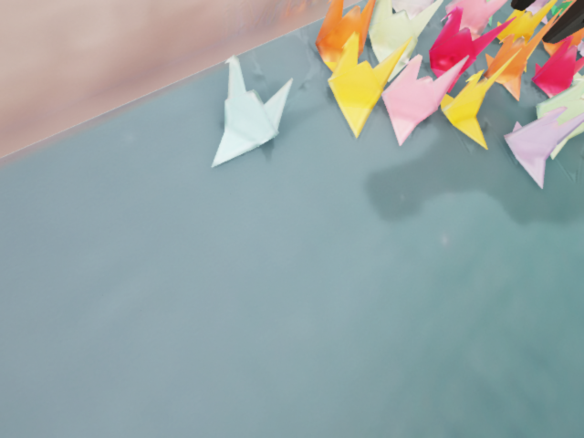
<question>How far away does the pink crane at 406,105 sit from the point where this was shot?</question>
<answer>Around 222 mm</answer>
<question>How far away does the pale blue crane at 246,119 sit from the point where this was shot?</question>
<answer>Around 192 mm</answer>
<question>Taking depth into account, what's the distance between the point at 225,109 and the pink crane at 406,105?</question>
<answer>Around 120 mm</answer>
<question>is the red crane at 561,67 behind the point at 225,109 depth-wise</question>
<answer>Yes</answer>
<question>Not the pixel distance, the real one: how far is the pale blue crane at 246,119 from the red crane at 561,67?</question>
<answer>Around 252 mm</answer>
